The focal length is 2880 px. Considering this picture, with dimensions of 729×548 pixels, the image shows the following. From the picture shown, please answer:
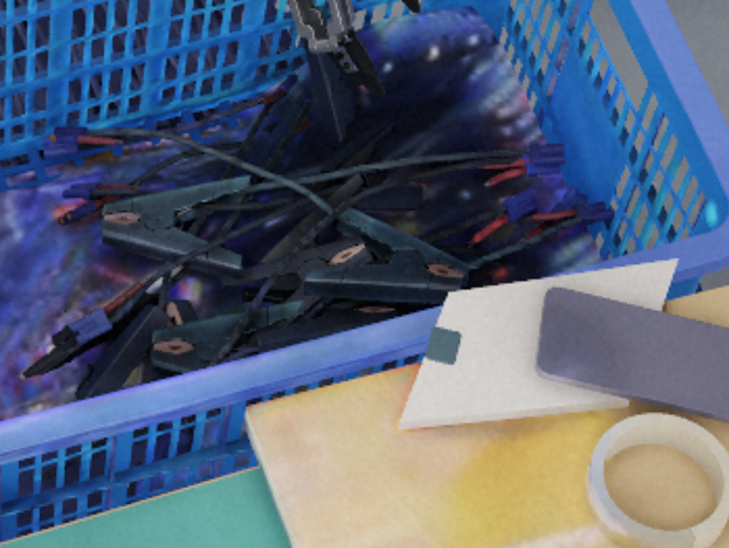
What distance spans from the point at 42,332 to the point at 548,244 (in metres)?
0.399

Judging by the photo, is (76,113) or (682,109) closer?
(682,109)

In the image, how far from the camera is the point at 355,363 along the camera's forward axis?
193.0cm

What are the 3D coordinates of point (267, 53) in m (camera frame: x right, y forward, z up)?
(-0.083, 2.478, 0.190)

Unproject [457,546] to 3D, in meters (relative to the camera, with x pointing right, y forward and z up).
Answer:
(0.057, 1.775, -0.168)

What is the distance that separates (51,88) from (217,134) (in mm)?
155

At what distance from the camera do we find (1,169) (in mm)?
2333

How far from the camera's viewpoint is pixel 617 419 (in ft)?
6.031

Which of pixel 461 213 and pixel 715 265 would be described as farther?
pixel 461 213

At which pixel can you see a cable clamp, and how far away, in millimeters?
(373, 282), 2171 millimeters

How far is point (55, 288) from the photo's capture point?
2251 millimetres

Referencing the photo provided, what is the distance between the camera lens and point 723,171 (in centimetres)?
203.8

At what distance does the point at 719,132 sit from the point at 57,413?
52.3 centimetres

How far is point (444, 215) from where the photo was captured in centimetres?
226.2

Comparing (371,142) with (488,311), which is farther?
(371,142)

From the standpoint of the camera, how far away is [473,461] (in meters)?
1.810

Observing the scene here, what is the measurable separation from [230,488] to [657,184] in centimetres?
119.3

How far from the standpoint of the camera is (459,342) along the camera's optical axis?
1.846m
